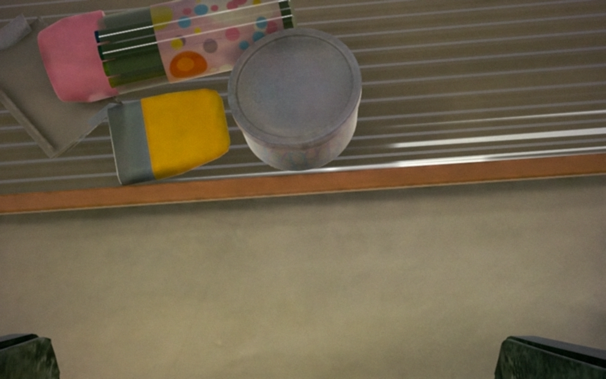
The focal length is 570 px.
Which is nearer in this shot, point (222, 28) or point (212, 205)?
point (222, 28)

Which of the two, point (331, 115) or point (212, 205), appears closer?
point (331, 115)

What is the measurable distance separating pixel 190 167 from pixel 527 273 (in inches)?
6.67

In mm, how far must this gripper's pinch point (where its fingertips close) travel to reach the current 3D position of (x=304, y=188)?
179

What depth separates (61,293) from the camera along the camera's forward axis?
0.288 meters

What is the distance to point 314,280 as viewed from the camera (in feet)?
0.918

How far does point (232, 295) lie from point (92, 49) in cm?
13.5

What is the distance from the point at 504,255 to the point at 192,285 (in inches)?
6.01

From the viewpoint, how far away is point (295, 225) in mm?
292

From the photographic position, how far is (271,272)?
0.929ft

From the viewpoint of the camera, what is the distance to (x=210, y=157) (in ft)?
0.921

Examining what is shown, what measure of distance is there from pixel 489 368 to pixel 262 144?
142 mm

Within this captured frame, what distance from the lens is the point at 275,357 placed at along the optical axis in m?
0.267

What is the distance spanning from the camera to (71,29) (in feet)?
0.896

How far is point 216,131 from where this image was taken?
0.285 m

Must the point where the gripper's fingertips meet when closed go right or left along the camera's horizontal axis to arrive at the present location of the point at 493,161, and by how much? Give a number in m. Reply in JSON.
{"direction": "right", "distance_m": 0.092}

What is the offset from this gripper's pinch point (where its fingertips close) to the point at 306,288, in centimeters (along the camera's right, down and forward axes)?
(0.7, 2.6, 18.9)

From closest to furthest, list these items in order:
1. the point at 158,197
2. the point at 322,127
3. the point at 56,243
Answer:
the point at 322,127 → the point at 158,197 → the point at 56,243

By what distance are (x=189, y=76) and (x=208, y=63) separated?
0.043 feet

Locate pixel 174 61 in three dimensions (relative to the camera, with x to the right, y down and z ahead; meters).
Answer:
(-0.062, -0.061, 0.275)

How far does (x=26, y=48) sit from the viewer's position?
32.0 centimetres

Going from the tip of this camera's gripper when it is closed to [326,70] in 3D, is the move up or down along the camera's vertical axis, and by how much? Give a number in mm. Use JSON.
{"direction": "up", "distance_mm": 76}

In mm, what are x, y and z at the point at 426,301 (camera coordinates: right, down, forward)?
(58, 53, 272)

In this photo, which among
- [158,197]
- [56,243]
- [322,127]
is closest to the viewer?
[322,127]

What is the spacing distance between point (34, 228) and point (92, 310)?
58 millimetres

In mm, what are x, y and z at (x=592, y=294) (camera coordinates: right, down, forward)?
(134, 48, 267)

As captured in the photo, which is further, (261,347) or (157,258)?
(157,258)
